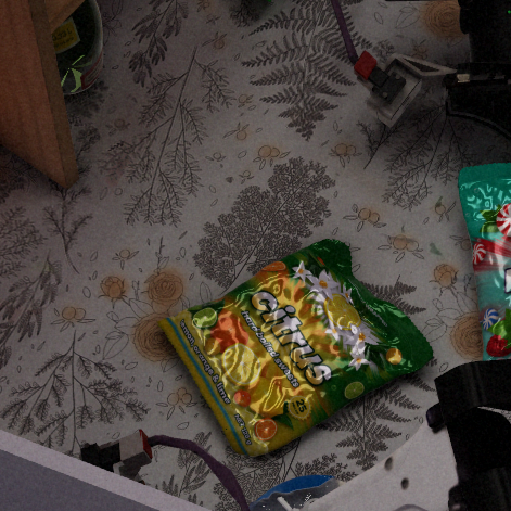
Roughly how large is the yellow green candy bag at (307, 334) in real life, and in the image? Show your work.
Actual size ≈ 15.0 cm
Edges: (201, 393), (375, 297)
Apparent size = sqrt((375 - 201)^2 + (393 - 297)^2) = 199 px
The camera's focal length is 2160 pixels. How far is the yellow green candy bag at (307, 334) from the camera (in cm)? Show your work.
Depth = focal length * actual size / apparent size = 2160 * 15.0 / 199 = 162.8 cm
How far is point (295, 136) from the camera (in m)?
1.716
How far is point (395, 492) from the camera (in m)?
1.157
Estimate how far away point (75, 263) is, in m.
1.654
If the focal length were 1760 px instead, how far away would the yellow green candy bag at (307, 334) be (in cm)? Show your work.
Depth = focal length * actual size / apparent size = 1760 * 15.0 / 199 = 132.7 cm
